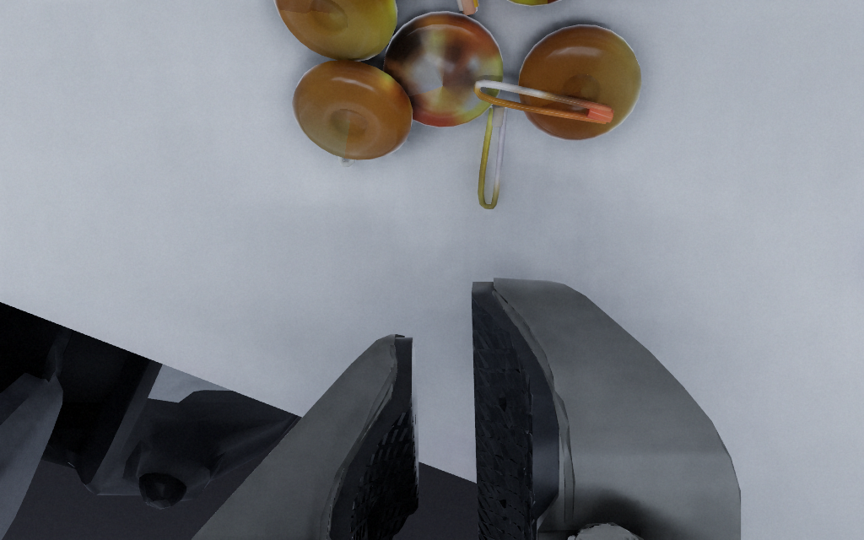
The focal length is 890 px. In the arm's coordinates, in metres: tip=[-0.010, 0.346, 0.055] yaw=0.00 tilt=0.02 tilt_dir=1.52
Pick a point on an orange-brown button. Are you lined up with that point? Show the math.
Orange-brown button: at (375, 125)
Going straight down, the gripper lands at: (450, 196)
Gap right in the image ≈ -0.011 m
Gap up in the image ≈ 0.022 m
Image right, in the arm's axes = (cos(yaw), sin(yaw)) = (cos(0.00), sin(0.00)) = (1.000, 0.000)
Image up, in the arm's axes = (-sin(yaw), cos(yaw)) = (0.000, 1.000)
Move = gap right × image right + gap up × image up = -0.011 × (1.000, 0.000) + 0.022 × (0.000, 1.000) = (-0.011, 0.022) m
Target = tip + move = (-0.010, 0.346) + (-0.011, 0.022) = (-0.021, 0.368) m
Length of the move = √((-0.011)² + 0.022²) = 0.025 m
Lined up (within 0.02 m)? 0.025 ≥ 0.02, so no
